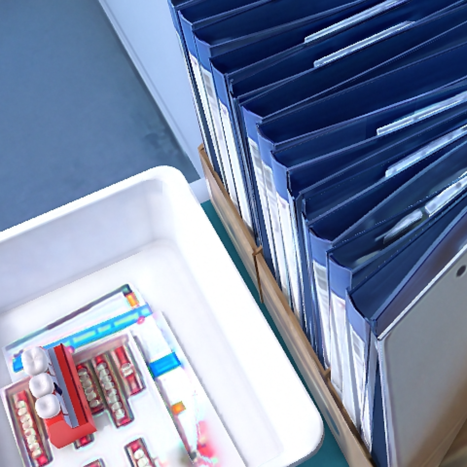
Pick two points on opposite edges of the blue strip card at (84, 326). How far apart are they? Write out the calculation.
Physical size ≈ 14.9 cm
Opposite edges: (7, 367), (142, 296)
Size in the image = √((142 − 7)² + (367 − 296)²) = 153 px
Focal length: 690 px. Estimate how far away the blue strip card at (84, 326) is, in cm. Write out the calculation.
Depth = focal length × physical size ÷ size in the image = 690 × 14.9 ÷ 153 = 67.2 cm
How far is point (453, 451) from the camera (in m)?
0.64
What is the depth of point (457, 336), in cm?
47.6
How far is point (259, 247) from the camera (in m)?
0.64
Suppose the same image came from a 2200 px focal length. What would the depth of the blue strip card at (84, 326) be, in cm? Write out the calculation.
Depth = focal length × physical size ÷ size in the image = 2200 × 14.9 ÷ 153 = 214.2 cm
